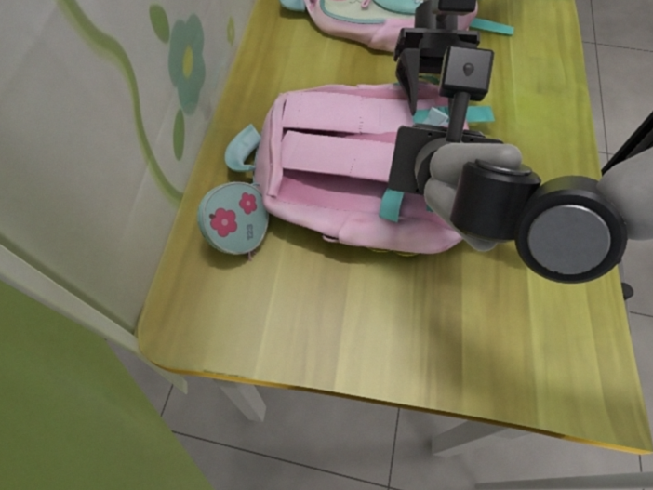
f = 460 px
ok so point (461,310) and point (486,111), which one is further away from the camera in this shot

Point (486,111)

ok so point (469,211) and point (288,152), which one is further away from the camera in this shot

Point (288,152)

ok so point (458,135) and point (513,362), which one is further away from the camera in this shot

Point (513,362)

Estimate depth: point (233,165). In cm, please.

Around 61.9 centimetres

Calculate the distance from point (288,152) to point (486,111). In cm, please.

Around 30.2 centimetres

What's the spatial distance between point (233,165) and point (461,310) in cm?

Around 35.2 centimetres

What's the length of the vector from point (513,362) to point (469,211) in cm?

Around 26.2 centimetres

